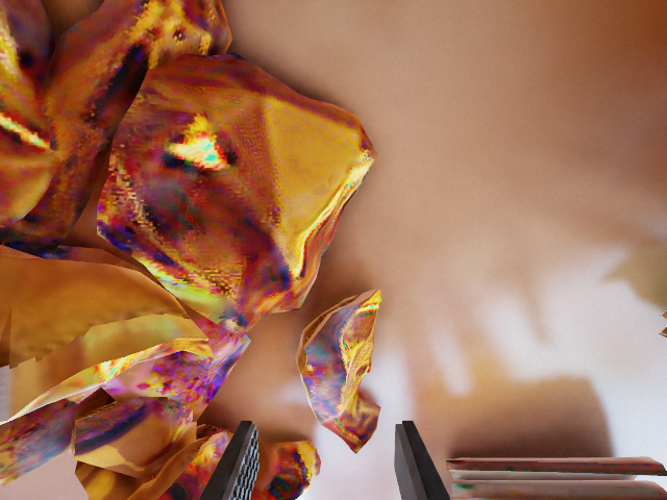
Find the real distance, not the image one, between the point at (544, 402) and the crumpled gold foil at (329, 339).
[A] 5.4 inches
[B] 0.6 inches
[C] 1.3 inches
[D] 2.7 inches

A

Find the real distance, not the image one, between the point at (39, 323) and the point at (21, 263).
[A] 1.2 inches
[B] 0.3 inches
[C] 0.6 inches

A

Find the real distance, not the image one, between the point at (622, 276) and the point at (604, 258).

0.5 inches

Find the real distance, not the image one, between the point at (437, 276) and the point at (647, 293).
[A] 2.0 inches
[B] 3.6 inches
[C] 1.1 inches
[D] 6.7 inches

B

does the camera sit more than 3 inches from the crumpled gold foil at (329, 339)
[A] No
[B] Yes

B

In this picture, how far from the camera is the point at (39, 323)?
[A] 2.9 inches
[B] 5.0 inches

A

